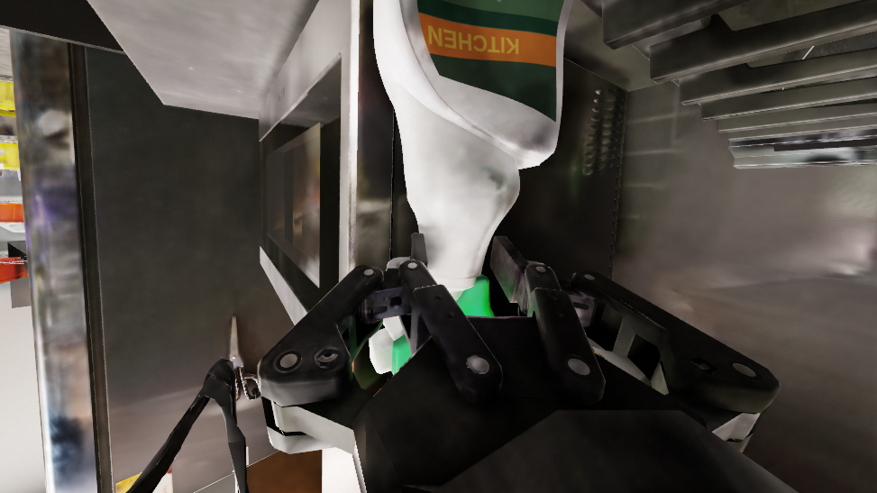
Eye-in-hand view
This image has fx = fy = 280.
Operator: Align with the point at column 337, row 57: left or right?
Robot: Left
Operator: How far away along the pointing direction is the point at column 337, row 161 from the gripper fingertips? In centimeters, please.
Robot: 3.6 cm
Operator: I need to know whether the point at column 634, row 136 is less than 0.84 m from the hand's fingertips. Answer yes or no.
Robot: Yes
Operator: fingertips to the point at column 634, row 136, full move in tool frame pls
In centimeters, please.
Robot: 31.3 cm right, 4.9 cm up and 27.4 cm forward
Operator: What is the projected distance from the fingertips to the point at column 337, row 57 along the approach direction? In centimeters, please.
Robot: 5.0 cm
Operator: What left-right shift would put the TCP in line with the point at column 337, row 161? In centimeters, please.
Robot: 7.8 cm left
